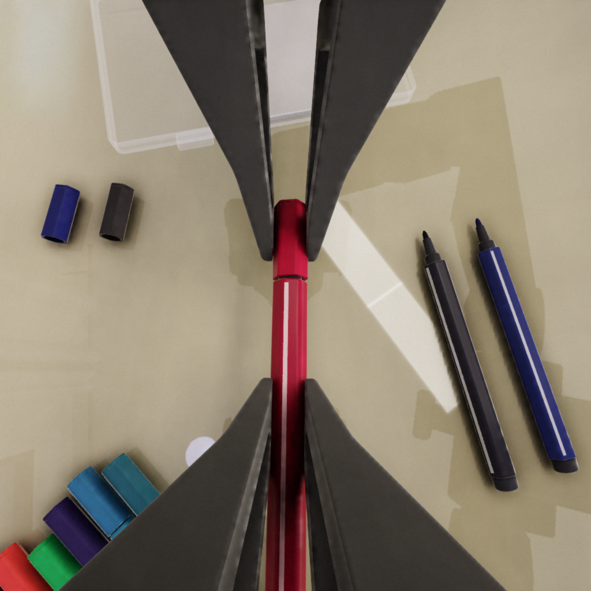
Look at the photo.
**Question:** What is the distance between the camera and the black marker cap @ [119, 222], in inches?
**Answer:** 6 inches

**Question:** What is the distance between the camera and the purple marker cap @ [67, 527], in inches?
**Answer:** 5 inches

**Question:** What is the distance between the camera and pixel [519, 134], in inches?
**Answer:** 8 inches

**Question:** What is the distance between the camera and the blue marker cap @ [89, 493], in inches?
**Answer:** 5 inches

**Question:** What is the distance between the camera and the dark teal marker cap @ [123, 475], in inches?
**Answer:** 6 inches

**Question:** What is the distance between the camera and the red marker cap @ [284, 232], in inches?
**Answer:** 4 inches

